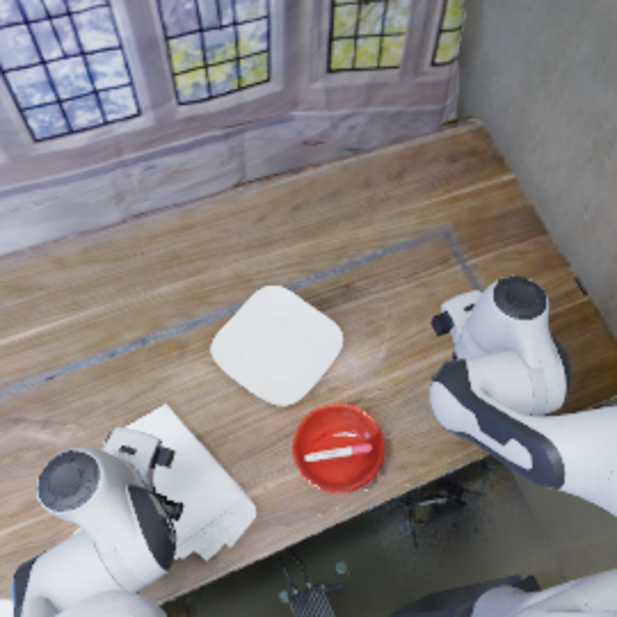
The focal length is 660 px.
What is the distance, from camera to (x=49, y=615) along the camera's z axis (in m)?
0.694

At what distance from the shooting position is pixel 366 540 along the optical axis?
1992 millimetres

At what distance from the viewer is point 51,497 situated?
0.752m

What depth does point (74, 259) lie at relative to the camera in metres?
1.409

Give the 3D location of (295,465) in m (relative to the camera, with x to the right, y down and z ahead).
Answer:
(-0.015, 0.282, 1.177)

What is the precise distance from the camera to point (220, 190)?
148.7cm

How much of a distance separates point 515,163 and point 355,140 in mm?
380

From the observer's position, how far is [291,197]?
1487 mm

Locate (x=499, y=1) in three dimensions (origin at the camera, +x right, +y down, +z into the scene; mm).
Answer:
(412, -643, 1411)

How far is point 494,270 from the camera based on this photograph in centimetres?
141.9

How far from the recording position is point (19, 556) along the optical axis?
116.0 centimetres

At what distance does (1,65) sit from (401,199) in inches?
31.27

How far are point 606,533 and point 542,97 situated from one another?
3.638ft
